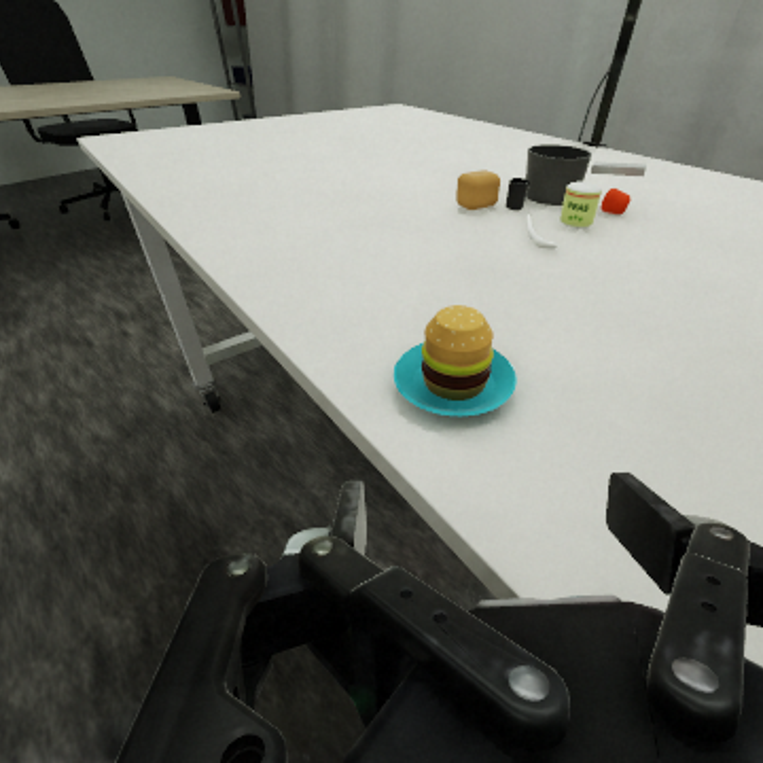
Q: Gripper-frame vertical error to the toy burger? Answer in centimetres. No need to be exact. Digits only. Use signs: + is down.
A: -4
Q: Estimate how far the blue dish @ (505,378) sits to the left or right of the gripper tips. Answer in centimetres. No need to be exact. Digits only. Count right as positive.
A: 6
Q: Where does pixel (649,598) sit laterally compared with the fingertips? Answer in centimetres. No need to be exact. Digits only. Count right as positive.
A: 10
Q: How far in front of the tool tip does the toy burger sit along the approach axis, ignoring sideways offset? Answer in centimetres. No need to be exact. Digits only.
A: 15
Q: How much should the hand move up or down, in its own frame, to line up with pixel (649,598)? Answer in centimetres. No need to be exact. Digits only. Count down as positive.
A: 8
Q: How much approach distance remains between the fingertips and the blue dish? Answer in centimetres. No need to be exact. Digits only.
A: 18
